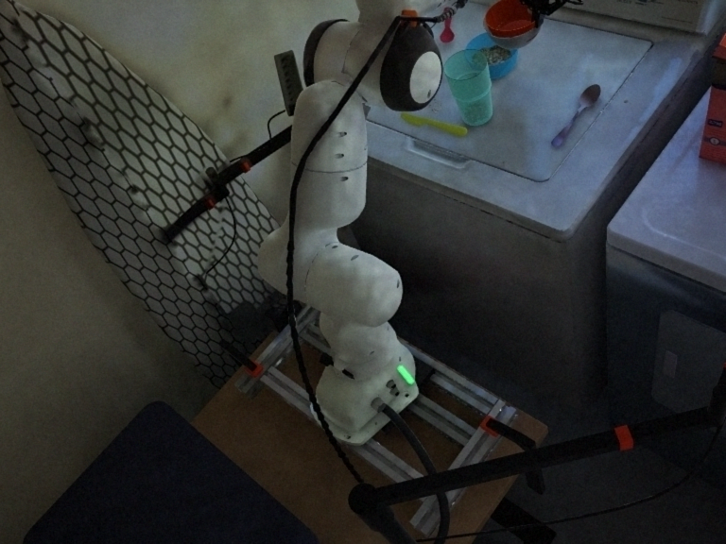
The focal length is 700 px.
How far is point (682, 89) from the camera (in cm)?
142.4
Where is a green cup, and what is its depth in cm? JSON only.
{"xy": [472, 97], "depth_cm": 139.0}
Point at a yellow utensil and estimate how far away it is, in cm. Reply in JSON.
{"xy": [454, 128], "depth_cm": 147.6}
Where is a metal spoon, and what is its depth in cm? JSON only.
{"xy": [591, 99], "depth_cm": 141.9}
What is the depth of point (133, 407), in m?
1.672
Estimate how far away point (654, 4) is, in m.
1.450
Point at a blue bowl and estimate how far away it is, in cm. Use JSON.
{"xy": [495, 73], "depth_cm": 150.5}
